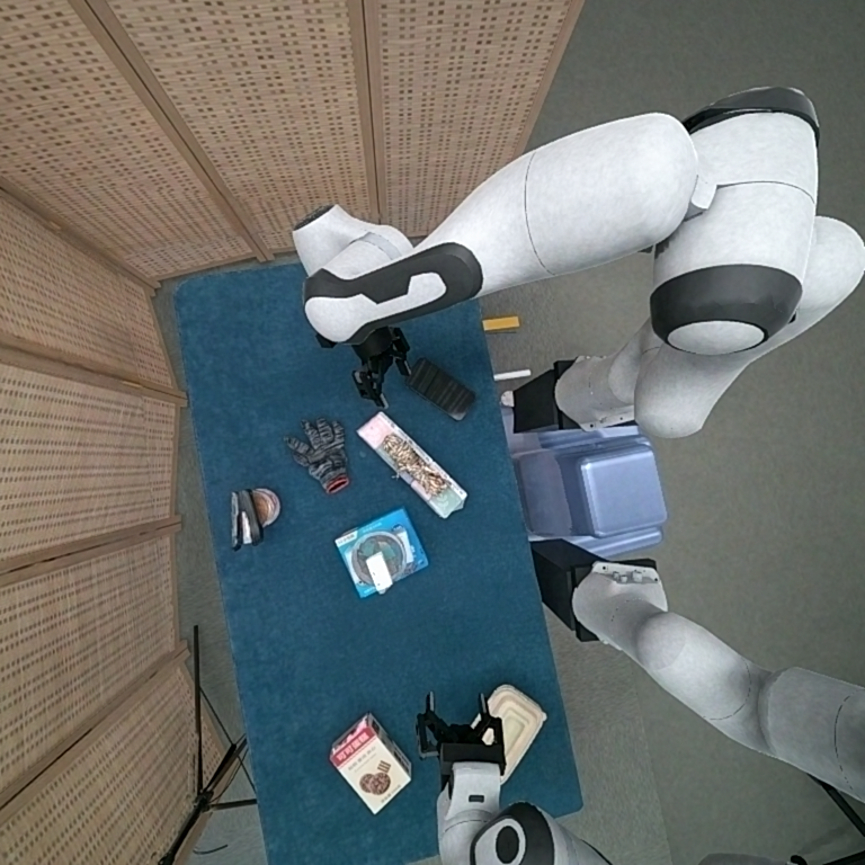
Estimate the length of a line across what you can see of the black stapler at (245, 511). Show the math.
Actual size ≈ 11.1 cm
Edges: (245, 489), (247, 542)
Size in pixels = √((247 - 245)² + (542 - 489)²) = 53 px
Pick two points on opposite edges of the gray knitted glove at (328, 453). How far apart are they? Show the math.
Actual size ≈ 14.5 cm
Edges: (301, 426), (346, 471)
Size in pixels = √((346 - 301)² + (471 - 426)²) = 64 px
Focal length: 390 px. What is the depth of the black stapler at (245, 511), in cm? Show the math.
Depth = focal length · actual size / size in pixels = 390 · 11.1 / 53 = 81.7 cm
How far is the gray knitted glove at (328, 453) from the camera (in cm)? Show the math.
Depth = focal length · actual size / size in pixels = 390 · 14.5 / 64 = 88.4 cm
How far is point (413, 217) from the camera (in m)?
1.571
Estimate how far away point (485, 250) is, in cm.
36.2
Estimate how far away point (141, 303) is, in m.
1.507
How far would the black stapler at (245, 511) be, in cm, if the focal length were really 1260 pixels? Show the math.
Depth = focal length · actual size / size in pixels = 1260 · 11.1 / 53 = 263.9 cm
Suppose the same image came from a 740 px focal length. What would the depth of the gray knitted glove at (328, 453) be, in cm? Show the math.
Depth = focal length · actual size / size in pixels = 740 · 14.5 / 64 = 167.7 cm
